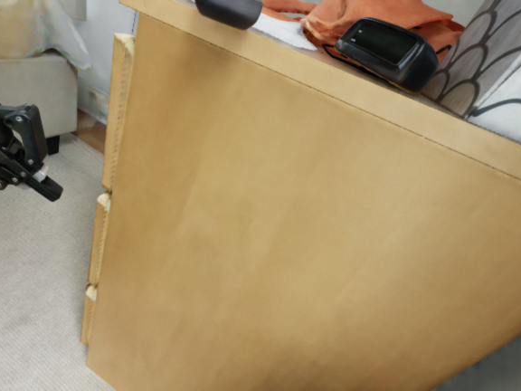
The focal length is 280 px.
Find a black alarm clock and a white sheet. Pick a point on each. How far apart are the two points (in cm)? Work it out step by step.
Black alarm clock: pixel (399, 66), depth ~ 24.0 cm
White sheet: pixel (290, 30), depth ~ 33.4 cm
Difference in the image plane ~ 11.3 cm
Depth difference = 33.4 - 24.0 = 9.4 cm
Distance = sqrt(difference in the image plane**2 + depth difference**2) = sqrt(11.3**2 + 9.4**2) = 14.7 cm
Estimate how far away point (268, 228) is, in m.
0.314
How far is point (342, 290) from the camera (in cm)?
30.4
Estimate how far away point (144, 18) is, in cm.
28.4
